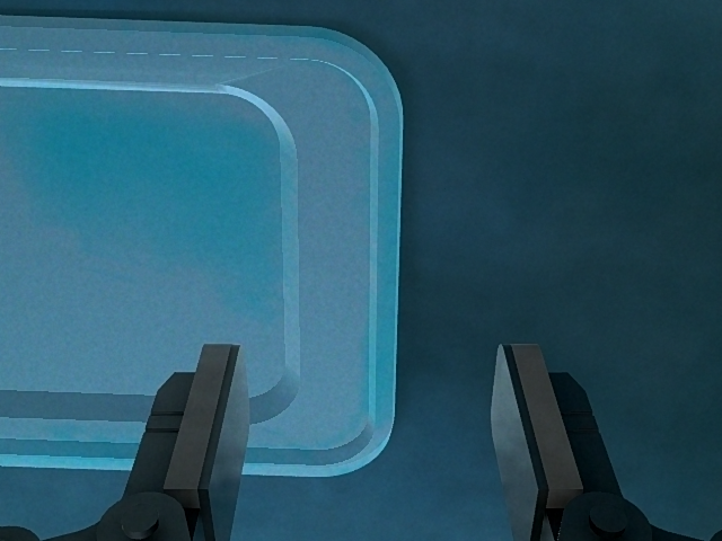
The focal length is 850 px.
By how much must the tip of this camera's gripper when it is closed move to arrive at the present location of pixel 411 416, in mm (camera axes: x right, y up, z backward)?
(11, -15, -67)

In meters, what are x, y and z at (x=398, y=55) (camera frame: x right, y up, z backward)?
(0.008, 0.043, -0.171)

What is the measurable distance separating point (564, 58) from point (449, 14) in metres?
0.03

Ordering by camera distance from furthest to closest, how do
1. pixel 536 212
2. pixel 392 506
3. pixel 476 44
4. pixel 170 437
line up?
1. pixel 392 506
2. pixel 536 212
3. pixel 476 44
4. pixel 170 437

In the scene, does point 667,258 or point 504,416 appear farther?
point 667,258

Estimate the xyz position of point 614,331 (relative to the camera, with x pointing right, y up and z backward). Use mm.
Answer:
(62, -15, -209)

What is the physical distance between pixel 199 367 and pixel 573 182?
92 millimetres

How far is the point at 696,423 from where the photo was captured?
8.88 inches

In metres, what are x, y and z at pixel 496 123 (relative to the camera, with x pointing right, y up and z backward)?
(0.029, 0.031, -0.179)

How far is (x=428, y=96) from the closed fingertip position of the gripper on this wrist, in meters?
0.06

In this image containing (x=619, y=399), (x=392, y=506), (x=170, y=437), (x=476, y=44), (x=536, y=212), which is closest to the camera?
(x=170, y=437)

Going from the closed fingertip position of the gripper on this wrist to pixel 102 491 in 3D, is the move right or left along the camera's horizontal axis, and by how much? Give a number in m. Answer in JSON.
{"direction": "left", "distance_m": 0.075}

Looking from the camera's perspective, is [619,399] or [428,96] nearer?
[428,96]

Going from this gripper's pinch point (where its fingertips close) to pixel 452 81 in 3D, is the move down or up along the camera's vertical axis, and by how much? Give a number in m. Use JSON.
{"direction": "up", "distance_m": 0.062}

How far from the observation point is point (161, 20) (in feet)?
0.55

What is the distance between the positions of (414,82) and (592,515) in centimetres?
9.5

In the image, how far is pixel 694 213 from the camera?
19.1 cm

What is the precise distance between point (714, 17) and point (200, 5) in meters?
0.10

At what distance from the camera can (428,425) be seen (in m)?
0.23

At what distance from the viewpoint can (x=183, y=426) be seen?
134 millimetres

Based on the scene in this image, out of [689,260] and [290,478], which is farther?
[290,478]

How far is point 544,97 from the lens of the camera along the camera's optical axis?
0.18 metres

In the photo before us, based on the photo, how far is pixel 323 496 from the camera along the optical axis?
9.44 inches

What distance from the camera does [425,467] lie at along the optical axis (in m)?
0.23

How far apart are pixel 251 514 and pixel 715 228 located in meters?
0.15

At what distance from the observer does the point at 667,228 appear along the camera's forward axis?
0.633 ft

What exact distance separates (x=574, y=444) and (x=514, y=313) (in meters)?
0.07
